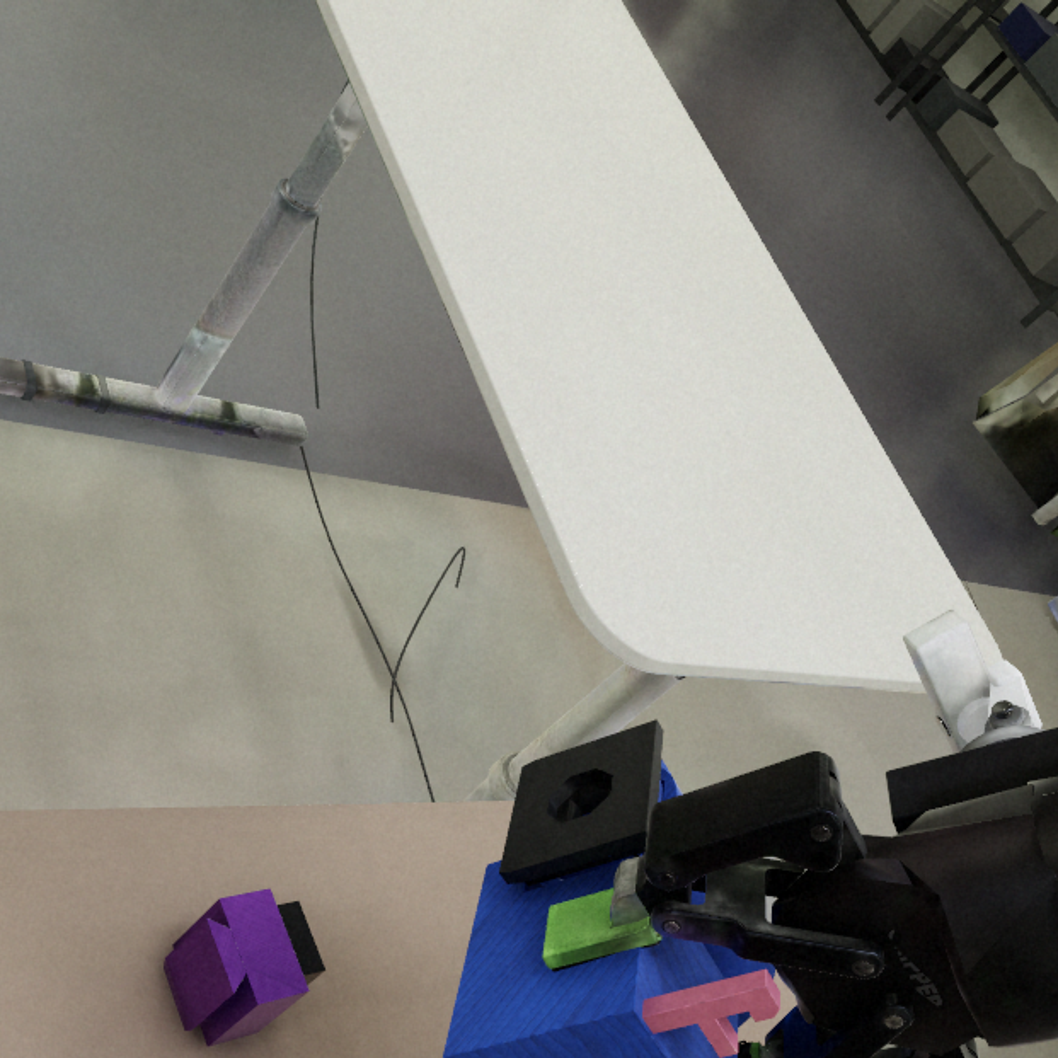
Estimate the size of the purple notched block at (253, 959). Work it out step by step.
True size ≈ 6.9 cm
Edges: (172, 991), (313, 937)
Size in the image = √((313 - 172)² + (991 - 937)²) = 151 px
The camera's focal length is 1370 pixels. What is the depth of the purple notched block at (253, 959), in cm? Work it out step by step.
Distance = focal length · true size / size in the image = 1370 · 6.9 / 151 = 62.6 cm
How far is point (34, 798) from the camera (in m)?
1.69
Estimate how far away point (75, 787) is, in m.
1.73
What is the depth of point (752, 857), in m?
0.39
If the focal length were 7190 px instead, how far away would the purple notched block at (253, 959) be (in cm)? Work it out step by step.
Distance = focal length · true size / size in the image = 7190 · 6.9 / 151 = 328.5 cm
